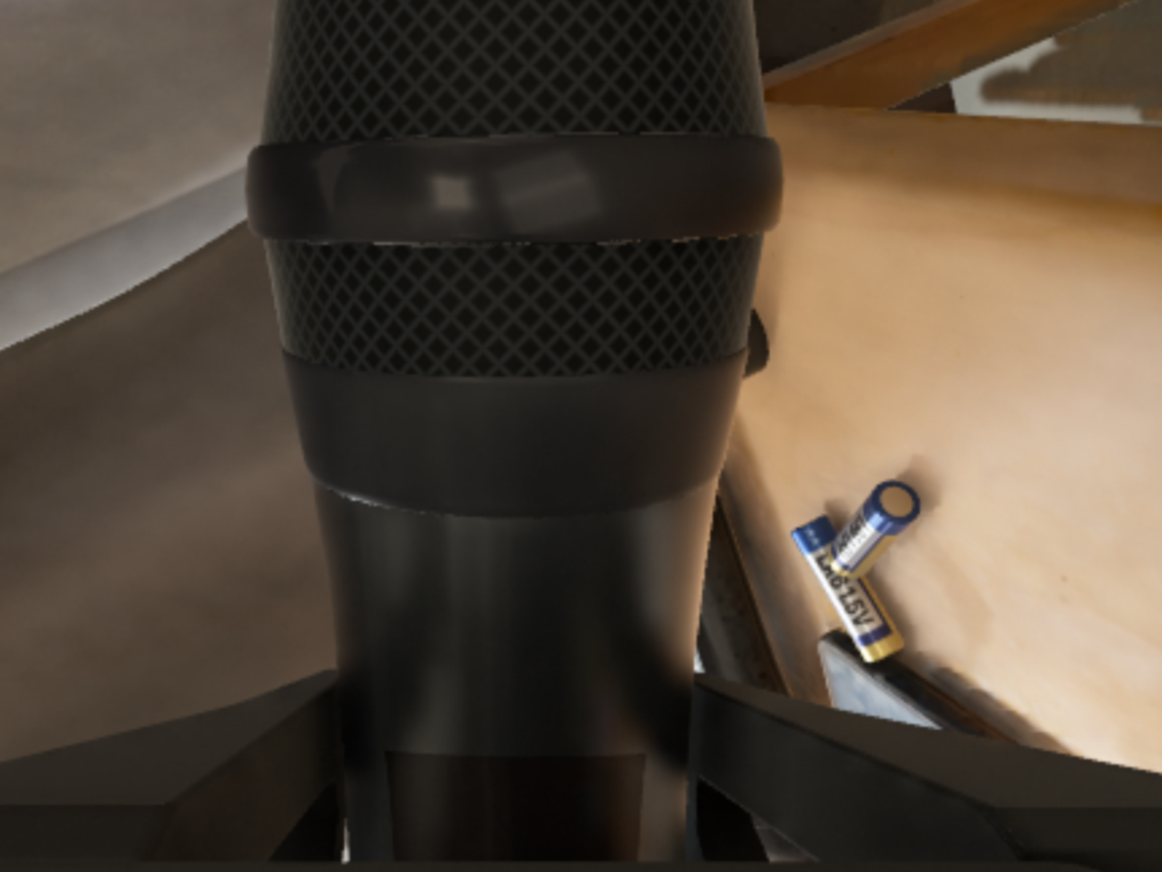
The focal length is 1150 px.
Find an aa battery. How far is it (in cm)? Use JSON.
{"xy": [851, 596], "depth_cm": 38.9}
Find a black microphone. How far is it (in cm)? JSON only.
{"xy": [488, 254], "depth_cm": 9.0}
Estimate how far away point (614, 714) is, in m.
0.103
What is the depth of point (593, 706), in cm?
10.2
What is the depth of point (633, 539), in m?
0.099
